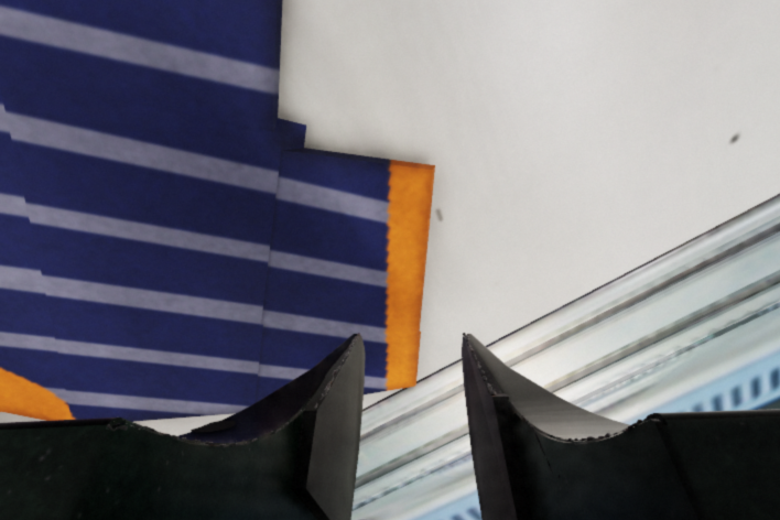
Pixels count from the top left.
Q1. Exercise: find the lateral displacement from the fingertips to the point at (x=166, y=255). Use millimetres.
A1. left: 84

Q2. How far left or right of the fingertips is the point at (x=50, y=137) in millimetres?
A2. left: 104

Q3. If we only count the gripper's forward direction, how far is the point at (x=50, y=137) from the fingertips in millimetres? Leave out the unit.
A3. 40

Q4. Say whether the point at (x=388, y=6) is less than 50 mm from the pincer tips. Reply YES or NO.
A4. NO

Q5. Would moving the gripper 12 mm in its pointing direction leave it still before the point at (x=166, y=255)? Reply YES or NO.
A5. YES

